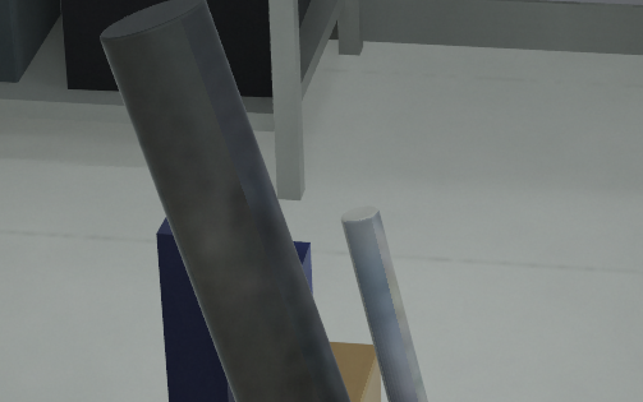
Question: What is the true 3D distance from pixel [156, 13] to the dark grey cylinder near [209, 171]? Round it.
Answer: 0.1 m

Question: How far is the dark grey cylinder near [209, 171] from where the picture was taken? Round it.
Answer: 1.5 m

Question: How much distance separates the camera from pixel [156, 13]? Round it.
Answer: 1.6 m

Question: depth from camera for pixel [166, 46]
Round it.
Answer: 1.5 m

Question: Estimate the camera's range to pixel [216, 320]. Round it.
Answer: 1.6 m

